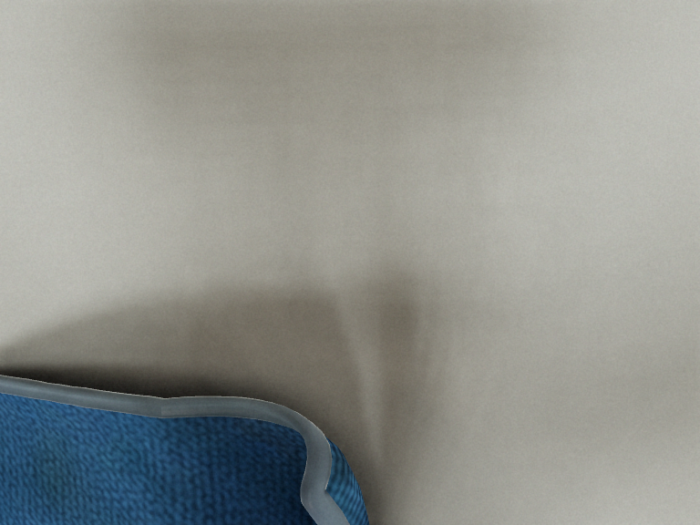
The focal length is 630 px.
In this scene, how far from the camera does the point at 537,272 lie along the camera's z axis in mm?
123

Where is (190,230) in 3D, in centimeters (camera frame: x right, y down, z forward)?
(-3.1, -0.6, 12.5)

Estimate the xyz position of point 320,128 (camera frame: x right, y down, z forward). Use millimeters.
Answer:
(-6, -25, 119)

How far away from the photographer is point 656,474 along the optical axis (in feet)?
0.429

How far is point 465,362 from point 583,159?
0.045 metres

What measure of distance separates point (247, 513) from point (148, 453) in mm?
22

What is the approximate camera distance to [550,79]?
0.115 meters

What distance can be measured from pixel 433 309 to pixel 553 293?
0.023m

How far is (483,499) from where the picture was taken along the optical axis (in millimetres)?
134

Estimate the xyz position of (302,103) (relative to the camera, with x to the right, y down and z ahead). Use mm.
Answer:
(-9, -30, 118)

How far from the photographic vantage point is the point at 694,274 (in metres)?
0.121

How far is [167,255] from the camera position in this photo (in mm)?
126

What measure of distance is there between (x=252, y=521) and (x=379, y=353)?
4.1cm

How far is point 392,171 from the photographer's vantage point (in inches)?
4.72

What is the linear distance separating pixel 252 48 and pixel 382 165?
0.105 ft

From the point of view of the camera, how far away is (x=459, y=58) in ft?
0.376

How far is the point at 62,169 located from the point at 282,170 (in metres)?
0.043

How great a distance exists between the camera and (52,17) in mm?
117
